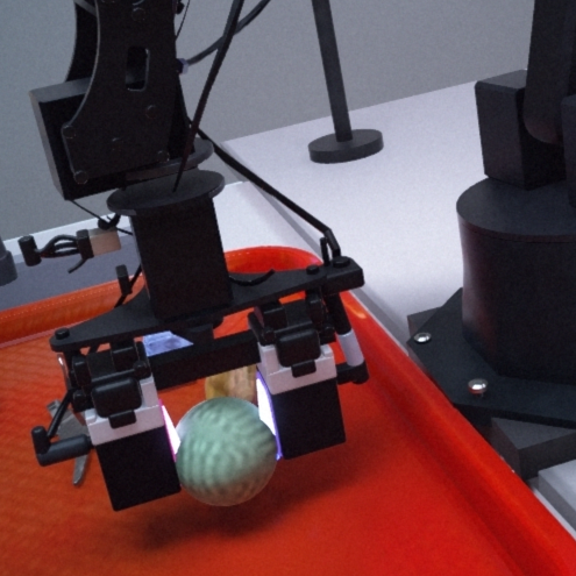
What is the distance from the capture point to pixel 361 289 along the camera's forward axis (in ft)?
1.80

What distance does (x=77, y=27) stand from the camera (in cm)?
32.1

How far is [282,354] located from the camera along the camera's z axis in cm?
34.0

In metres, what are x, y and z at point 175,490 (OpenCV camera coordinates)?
(-0.042, 0.076, 0.349)

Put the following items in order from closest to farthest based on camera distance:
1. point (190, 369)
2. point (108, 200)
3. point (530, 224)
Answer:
point (108, 200) → point (190, 369) → point (530, 224)

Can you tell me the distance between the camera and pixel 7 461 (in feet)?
1.46

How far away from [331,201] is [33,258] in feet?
1.37

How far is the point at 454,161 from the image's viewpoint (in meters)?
0.76

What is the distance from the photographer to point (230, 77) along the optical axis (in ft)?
7.34

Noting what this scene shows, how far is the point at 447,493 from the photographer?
1.171ft

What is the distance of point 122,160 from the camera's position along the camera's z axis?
0.986 feet

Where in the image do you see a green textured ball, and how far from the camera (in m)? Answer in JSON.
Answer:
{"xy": [235, 434], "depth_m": 0.341}

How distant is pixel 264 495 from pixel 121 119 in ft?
0.55

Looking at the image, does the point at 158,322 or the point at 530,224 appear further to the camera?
the point at 530,224

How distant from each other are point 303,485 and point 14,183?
1.96 m

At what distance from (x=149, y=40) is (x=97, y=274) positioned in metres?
0.49

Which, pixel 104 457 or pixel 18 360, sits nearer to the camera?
pixel 104 457

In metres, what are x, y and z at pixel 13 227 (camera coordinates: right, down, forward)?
(-0.654, -0.145, 2.232)
